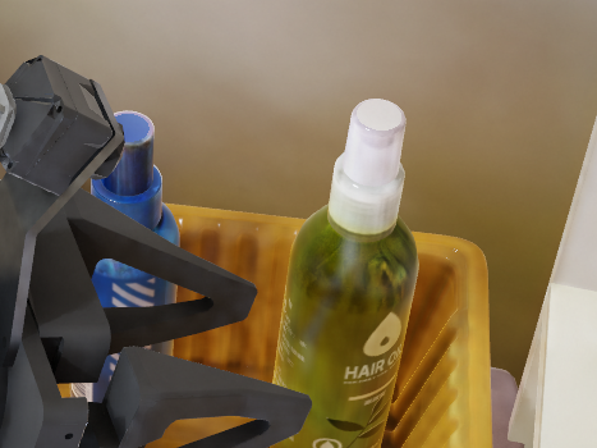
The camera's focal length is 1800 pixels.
1. From the camera's point of view, is the point at column 495, row 131 or the point at column 480, row 261 farther away?
The point at column 495, row 131
2. does the point at column 162, row 275 exceed 120 cm in distance from the camera
Write 1 for yes and 0 for no.
0
3. Is the camera more than 200 cm away from the point at column 481, row 362? Write 1 for yes and 0 for no.
0
4. what depth is the point at column 534, row 325 at
101.0 cm
5. How far away does the point at column 387, row 270 sit from the point where this was shot?
64.0 cm
